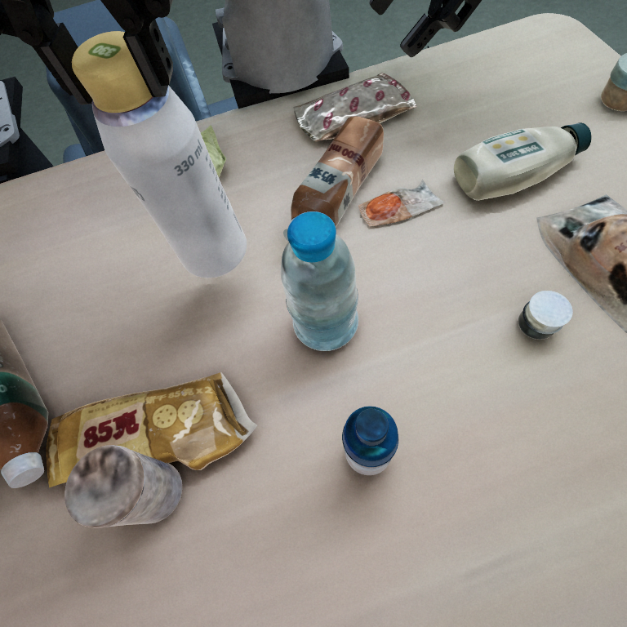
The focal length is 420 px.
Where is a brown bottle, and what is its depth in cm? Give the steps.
Location: (350, 164)
Edge pixels: (318, 161), (359, 187)
Size in pixels = √((359 − 318)² + (187 − 161)²) = 49 px
True size ≈ 5.9 cm
Depth = focal length × true size ÷ size in pixels = 420 × 5.9 ÷ 49 = 50.6 cm
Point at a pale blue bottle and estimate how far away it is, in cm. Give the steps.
Location: (308, 292)
Edge pixels: (285, 299), (357, 289)
Size in pixels = √((357 − 285)² + (299 − 289)²) = 73 px
True size ≈ 6.2 cm
Depth = focal length × true size ÷ size in pixels = 420 × 6.2 ÷ 73 = 35.7 cm
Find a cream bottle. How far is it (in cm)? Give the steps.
Location: (493, 170)
Edge pixels: (507, 132), (526, 187)
Size in pixels = √((526 − 507)² + (187 − 132)²) = 58 px
True size ≈ 6.8 cm
Depth = focal length × true size ÷ size in pixels = 420 × 6.8 ÷ 58 = 49.2 cm
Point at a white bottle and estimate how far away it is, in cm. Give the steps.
Location: (195, 192)
Edge pixels: (136, 196), (212, 163)
Size in pixels = √((212 − 136)² + (196 − 163)²) = 83 px
True size ≈ 6.2 cm
Depth = focal length × true size ÷ size in pixels = 420 × 6.2 ÷ 83 = 31.4 cm
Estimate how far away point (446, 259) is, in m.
0.463
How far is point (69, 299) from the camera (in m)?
0.488
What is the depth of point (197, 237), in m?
0.347
